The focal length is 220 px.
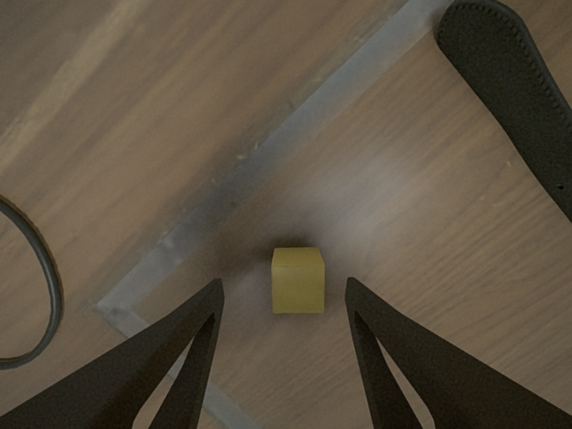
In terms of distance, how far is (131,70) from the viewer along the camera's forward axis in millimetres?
116

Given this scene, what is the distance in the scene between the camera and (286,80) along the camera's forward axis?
116mm

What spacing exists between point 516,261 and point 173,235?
0.681ft

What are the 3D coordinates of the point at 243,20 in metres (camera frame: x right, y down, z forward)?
(-0.022, -0.098, 0.112)

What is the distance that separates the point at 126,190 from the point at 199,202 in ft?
0.140

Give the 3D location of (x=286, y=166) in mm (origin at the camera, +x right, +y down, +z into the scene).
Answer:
(0, -27, 124)

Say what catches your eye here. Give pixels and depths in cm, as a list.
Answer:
- yellow block (301,285): 10.9 cm
- belt (510,79): 10.2 cm

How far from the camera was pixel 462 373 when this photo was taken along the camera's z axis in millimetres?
47

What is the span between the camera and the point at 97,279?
0.454 ft

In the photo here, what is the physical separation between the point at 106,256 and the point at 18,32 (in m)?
0.125

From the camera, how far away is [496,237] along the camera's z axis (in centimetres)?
13.1

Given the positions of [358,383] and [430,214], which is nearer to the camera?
[430,214]

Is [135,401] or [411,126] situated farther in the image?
[411,126]

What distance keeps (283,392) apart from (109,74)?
220 mm

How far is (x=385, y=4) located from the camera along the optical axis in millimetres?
110

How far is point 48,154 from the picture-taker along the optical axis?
0.410ft

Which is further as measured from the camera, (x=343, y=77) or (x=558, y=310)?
(x=558, y=310)

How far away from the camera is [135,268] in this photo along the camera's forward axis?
0.137 metres
